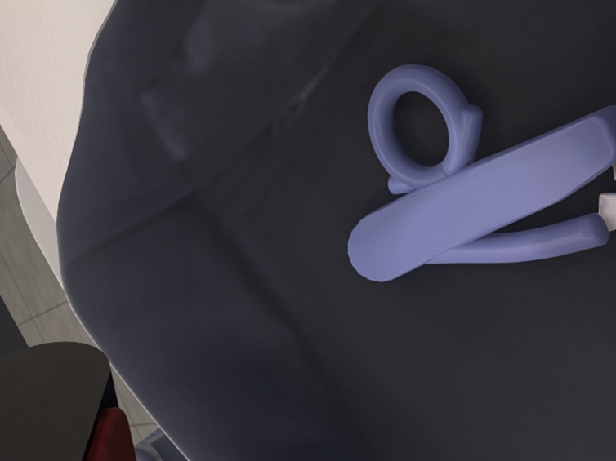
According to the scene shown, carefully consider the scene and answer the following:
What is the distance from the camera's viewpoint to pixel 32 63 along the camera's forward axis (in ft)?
1.301

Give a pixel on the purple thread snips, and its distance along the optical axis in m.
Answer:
(456, 186), 0.205 m

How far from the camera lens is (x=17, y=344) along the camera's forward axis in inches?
34.83

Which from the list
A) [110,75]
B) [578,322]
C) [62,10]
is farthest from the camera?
[62,10]

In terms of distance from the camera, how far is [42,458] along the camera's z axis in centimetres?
13.0

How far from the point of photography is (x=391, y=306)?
256mm

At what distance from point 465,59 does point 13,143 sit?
0.323 m

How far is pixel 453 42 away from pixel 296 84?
0.065 meters

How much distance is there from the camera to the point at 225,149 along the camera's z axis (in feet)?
0.957

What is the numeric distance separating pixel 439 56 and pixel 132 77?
0.143 m

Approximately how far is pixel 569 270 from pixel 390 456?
0.118 metres

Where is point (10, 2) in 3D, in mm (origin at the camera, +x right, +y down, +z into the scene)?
(-145, -111, 390)

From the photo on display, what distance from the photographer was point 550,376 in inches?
8.58

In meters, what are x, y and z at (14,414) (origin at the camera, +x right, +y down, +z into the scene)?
(-0.050, 0.032, 0.140)

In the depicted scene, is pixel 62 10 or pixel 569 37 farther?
pixel 62 10

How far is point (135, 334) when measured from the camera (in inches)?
12.90

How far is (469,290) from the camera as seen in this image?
22.8cm

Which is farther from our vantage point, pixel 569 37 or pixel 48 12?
pixel 48 12
